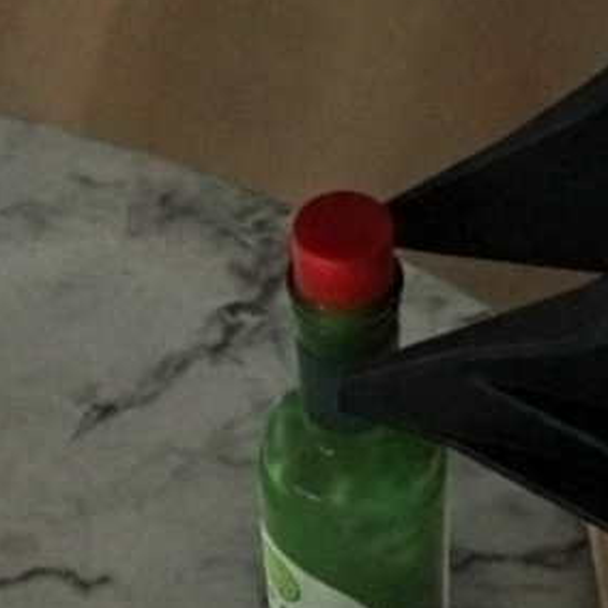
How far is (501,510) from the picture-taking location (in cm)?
65.2

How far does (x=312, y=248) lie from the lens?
0.48m

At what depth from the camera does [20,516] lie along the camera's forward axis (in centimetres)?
65.8

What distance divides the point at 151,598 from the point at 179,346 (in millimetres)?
94

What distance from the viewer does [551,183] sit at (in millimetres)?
498

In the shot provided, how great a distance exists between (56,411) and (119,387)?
0.02 meters

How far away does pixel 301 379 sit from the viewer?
0.52m

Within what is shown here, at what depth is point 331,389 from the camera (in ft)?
1.68

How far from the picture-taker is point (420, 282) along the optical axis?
711 millimetres

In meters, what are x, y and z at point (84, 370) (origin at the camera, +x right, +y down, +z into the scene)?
(-0.069, 0.021, 0.693)

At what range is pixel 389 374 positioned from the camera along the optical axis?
473 mm

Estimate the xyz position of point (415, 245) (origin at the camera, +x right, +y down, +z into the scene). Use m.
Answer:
(0.027, -0.014, 0.521)

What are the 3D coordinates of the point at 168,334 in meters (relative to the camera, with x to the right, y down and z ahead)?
(-0.043, 0.010, 0.702)

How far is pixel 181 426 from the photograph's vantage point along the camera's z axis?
67.7cm
